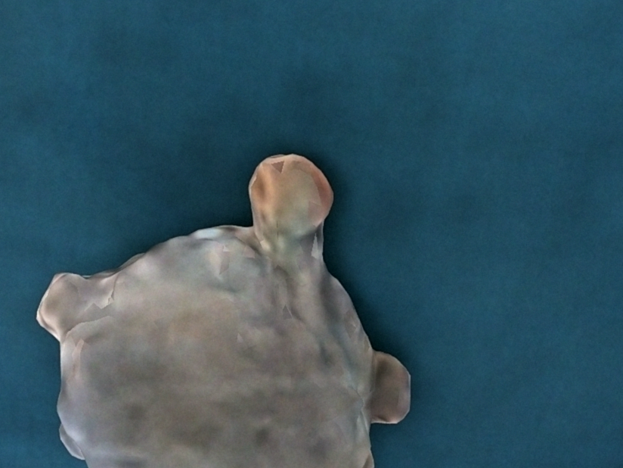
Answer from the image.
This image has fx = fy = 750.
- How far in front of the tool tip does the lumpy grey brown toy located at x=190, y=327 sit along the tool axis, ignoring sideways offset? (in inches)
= 1.1
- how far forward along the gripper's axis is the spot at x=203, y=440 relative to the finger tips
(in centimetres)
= 1.9
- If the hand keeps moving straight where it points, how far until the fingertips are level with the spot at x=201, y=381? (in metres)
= 0.023
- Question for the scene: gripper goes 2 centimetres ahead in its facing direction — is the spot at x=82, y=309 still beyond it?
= Yep
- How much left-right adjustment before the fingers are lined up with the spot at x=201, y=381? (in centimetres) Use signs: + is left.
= 2.0
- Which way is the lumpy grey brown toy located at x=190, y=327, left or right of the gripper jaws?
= left
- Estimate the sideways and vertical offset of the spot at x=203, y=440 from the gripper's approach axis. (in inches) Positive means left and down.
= 0.8, 0.6
